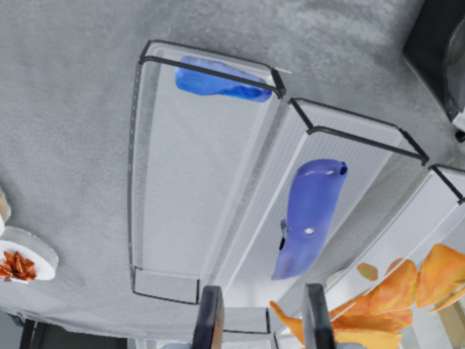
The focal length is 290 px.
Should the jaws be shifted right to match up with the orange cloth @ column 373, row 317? Yes.
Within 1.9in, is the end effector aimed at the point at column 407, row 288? No.
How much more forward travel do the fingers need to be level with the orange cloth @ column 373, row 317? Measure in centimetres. 4.8cm from the fingertips.
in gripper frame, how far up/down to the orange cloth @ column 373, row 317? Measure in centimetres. Shift 9.6cm down.
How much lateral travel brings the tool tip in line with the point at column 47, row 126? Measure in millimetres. About 156mm to the left, I think.
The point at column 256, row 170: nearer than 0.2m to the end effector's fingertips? Yes.
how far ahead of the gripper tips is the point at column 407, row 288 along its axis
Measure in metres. 0.033m forward.
